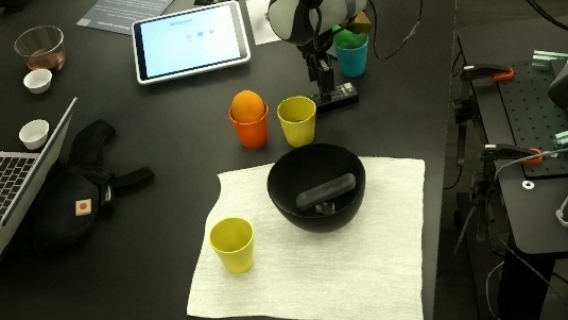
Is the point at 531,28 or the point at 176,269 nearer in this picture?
the point at 176,269

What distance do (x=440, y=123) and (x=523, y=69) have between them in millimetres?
193

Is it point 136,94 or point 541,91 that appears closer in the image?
point 541,91

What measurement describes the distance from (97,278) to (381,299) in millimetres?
513

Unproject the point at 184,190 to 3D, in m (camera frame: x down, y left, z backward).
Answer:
(0.061, 0.198, -1.392)

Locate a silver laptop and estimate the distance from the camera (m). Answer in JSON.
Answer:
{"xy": [0, 205], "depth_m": 1.411}

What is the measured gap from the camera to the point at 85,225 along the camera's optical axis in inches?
53.15

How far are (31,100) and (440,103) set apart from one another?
0.937 metres

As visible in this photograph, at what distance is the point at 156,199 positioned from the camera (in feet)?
4.545

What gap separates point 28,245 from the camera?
4.416ft

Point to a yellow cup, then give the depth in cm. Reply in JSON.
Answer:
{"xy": [225, 232], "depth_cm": 123.4}

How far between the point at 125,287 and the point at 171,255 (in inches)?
3.87

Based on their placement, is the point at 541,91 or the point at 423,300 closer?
the point at 423,300

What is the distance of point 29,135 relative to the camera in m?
1.549

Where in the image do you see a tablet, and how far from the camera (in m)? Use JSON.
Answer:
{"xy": [188, 46], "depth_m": 1.637}

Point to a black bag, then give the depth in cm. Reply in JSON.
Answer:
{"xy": [54, 209], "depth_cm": 135.3}

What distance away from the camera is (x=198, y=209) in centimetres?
135.3

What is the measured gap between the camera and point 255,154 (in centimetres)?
143.6

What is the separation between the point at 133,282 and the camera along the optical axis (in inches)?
49.37

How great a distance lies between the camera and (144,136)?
1.516 m

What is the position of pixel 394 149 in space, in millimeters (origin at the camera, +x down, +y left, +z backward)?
(-21, -220, -1397)
